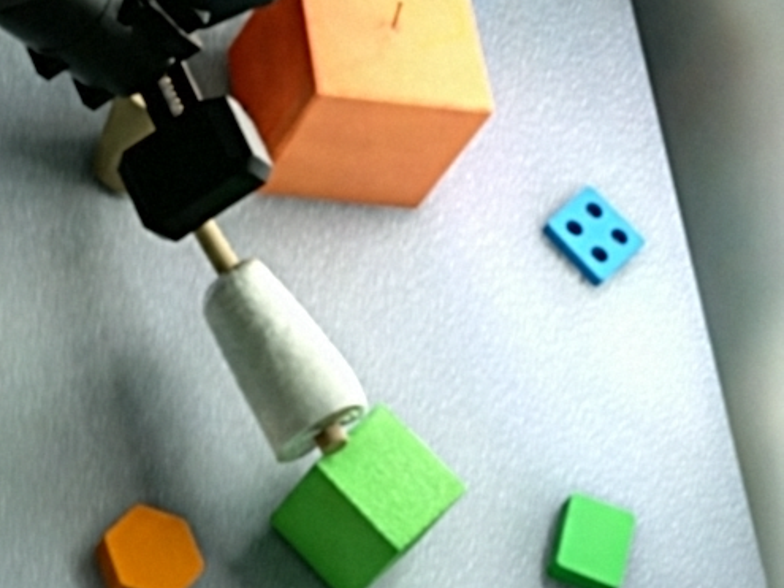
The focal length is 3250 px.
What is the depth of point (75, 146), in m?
1.731
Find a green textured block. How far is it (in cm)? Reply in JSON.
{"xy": [393, 500], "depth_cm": 158.4}
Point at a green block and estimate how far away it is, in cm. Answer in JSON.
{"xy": [588, 558], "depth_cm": 166.0}
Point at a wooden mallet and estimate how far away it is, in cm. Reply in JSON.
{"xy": [312, 389], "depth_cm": 157.8}
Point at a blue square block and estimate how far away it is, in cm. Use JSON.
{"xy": [586, 241], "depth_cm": 179.4}
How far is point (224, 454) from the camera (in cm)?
164.4
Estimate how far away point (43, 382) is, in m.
1.634
